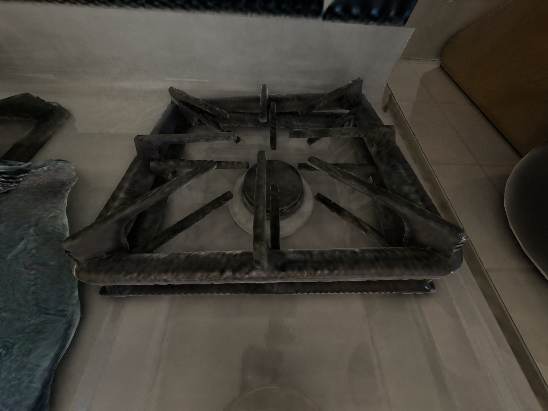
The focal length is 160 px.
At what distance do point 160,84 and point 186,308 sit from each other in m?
0.302

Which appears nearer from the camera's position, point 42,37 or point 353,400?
point 353,400

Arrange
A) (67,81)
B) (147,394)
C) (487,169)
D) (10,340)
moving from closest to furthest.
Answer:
1. (10,340)
2. (147,394)
3. (487,169)
4. (67,81)

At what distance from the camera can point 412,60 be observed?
11.58 inches

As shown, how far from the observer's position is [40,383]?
95mm

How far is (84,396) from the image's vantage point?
106mm

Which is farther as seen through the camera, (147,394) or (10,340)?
(147,394)

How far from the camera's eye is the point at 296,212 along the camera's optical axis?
0.624ft

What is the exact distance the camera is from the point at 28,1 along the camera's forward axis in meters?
0.183

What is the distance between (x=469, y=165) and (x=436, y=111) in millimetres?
96

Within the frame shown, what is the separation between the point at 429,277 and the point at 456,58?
0.379 meters

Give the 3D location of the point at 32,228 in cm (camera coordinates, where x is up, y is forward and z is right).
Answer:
(-1.7, 11.6, -17.2)

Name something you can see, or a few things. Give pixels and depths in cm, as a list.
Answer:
- burner grate [105, 254]: 11.2 cm

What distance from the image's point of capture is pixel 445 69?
0.278 meters

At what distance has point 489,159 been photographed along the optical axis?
0.637 ft

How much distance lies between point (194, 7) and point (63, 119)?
0.219 meters

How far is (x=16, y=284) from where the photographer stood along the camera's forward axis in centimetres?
10.2

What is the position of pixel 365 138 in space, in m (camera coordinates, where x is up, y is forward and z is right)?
(0.075, 0.184, 0.103)
